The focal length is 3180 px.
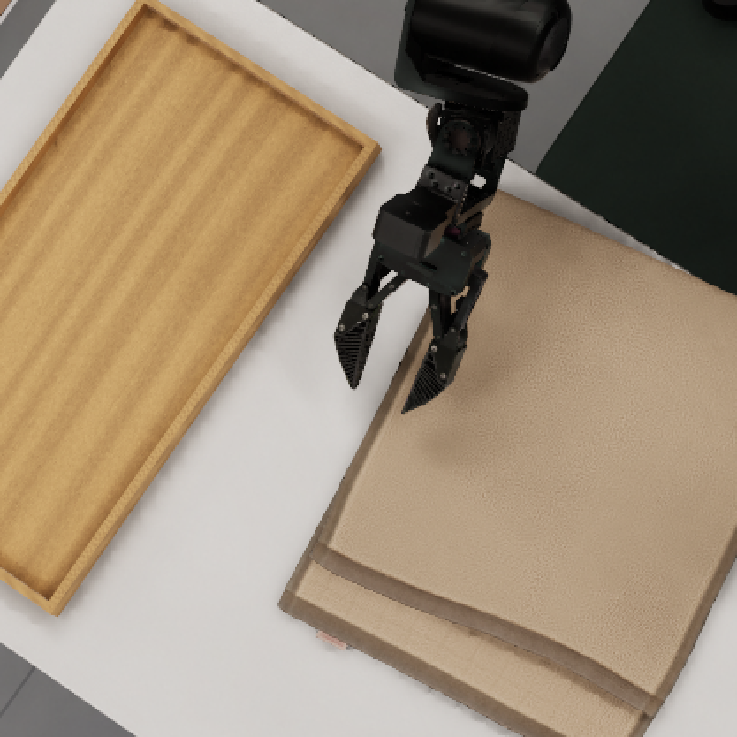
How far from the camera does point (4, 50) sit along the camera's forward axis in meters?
3.736

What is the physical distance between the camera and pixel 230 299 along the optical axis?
9.223ft

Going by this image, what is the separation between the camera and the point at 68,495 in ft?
9.189

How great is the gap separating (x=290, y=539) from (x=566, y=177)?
26.43 inches

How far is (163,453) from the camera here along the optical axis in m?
2.780

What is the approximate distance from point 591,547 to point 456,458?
0.140m

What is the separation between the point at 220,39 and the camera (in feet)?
9.405

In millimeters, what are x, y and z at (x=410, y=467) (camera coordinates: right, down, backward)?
(37, 86, -2755)

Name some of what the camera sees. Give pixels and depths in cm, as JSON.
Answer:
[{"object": "tan towel", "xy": [654, 405], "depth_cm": 273.2}, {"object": "wooden tray wall", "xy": [133, 15], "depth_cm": 285.7}]

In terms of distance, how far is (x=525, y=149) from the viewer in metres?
3.617

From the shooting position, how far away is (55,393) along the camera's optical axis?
9.252 ft

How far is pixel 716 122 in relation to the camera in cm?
326.3

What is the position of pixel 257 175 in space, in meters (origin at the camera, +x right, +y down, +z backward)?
(-0.099, -0.171, -2.829)
